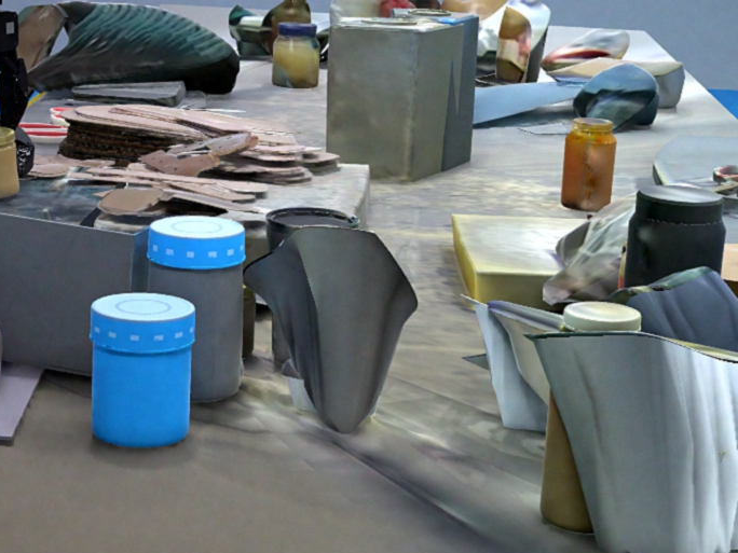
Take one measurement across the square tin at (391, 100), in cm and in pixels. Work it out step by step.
Real size ≈ 22.4 cm
Edges: (386, 180), (396, 26)
Apparent size = √((396 − 386)² + (180 − 26)²) = 154 px
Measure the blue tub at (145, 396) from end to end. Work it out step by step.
Real size ≈ 8.2 cm
Edges: (91, 395), (189, 397)
Apparent size = √((189 − 91)² + (397 − 395)²) = 98 px
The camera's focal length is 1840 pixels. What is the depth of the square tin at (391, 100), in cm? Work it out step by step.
Depth = focal length × real size ÷ apparent size = 1840 × 22.4 ÷ 154 = 267.6 cm
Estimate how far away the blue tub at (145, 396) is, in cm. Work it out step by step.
Depth = focal length × real size ÷ apparent size = 1840 × 8.2 ÷ 98 = 154.0 cm
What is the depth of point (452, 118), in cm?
275.8
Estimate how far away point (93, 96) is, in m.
3.121
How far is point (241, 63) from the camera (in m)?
3.767
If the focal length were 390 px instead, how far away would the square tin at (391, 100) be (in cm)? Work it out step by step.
Depth = focal length × real size ÷ apparent size = 390 × 22.4 ÷ 154 = 56.7 cm
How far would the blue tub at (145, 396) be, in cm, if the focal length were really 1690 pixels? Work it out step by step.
Depth = focal length × real size ÷ apparent size = 1690 × 8.2 ÷ 98 = 141.4 cm
